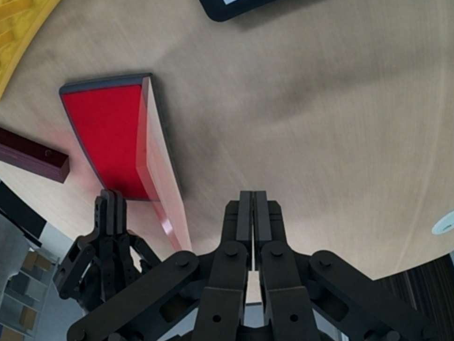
What's the left-right and up-down distance between where the gripper is pointing and the dark red folding fan? Give it in inches. 9.5 in to the left and 0.7 in up to line up with the dark red folding fan.
What's the left-right and up-down distance between where the gripper is pointing and the spot at pixel (351, 102)? Give it in inches. 2.6 in to the right and 1.8 in up to line up with the spot at pixel (351, 102).
What's the left-right and up-down distance between where the gripper is pointing and the spot at pixel (380, 23)? Give it in inches. 3.0 in to the right and 4.0 in up to line up with the spot at pixel (380, 23).
What's the left-right and up-down distance between where the gripper is pointing and the spot at pixel (410, 77)? Give it in inches. 4.3 in to the right and 2.8 in up to line up with the spot at pixel (410, 77).
Would the dark red folding fan remain out ahead of the end effector after it moves 1.3 in forward? yes
distance from camera to the spot at pixel (380, 23)? Give it in inches. Approximately 4.4 in.
